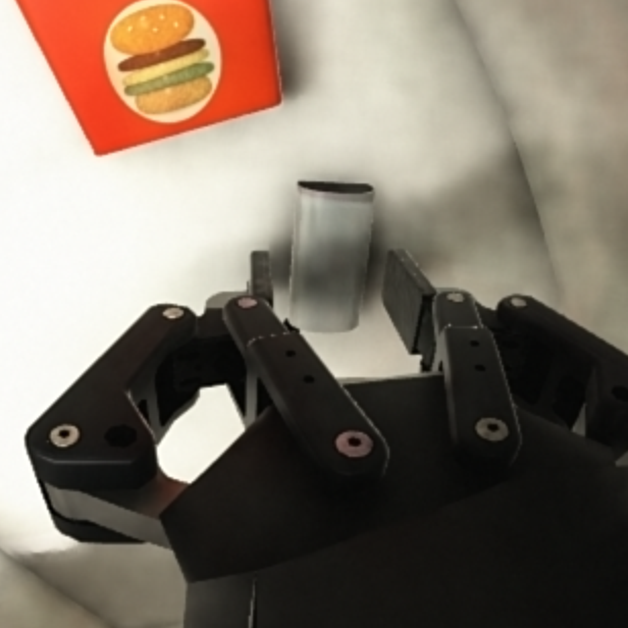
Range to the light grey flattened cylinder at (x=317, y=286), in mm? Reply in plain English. Close to 169 mm.
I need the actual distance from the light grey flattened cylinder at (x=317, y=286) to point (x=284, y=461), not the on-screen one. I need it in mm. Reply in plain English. Around 94 mm.
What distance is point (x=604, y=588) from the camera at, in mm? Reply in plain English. Point (x=604, y=588) sits about 34 mm away.
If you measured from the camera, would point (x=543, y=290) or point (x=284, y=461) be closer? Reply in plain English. Going with point (x=284, y=461).
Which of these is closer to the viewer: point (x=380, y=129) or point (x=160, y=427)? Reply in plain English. Point (x=160, y=427) is closer.
